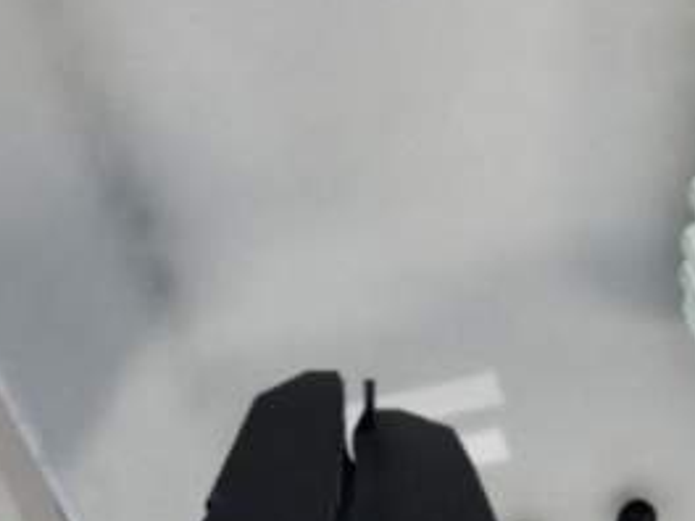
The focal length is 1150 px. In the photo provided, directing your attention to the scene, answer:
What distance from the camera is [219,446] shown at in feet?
0.612

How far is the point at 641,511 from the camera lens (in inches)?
7.53

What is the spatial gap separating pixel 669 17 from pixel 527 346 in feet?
0.182

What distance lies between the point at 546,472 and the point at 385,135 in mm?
71

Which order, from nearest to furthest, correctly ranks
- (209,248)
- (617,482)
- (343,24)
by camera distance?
(343,24)
(209,248)
(617,482)

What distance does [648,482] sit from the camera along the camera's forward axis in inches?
7.59

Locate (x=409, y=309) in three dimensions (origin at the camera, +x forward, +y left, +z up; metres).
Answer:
(0.171, -0.009, -0.007)

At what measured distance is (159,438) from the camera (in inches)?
6.69

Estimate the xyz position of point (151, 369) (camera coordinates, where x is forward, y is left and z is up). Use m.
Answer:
(0.167, 0.028, -0.016)

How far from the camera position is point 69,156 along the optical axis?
147 millimetres

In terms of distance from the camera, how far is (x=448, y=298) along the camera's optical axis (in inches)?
6.69

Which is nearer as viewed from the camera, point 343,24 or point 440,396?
point 343,24

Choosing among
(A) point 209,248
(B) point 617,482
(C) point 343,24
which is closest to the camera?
(C) point 343,24

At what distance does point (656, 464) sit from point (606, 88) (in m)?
0.072

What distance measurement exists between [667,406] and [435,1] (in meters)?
0.079

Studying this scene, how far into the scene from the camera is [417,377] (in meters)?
0.179

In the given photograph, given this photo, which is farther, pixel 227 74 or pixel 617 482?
pixel 617 482

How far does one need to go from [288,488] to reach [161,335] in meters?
0.057

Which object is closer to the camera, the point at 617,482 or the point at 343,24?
the point at 343,24

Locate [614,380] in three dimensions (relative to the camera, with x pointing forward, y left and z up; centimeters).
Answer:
(17.9, -4.2, -1.9)

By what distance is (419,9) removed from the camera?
0.143 meters

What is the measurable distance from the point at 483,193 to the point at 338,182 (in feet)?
0.066

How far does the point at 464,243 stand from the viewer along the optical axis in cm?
16.4
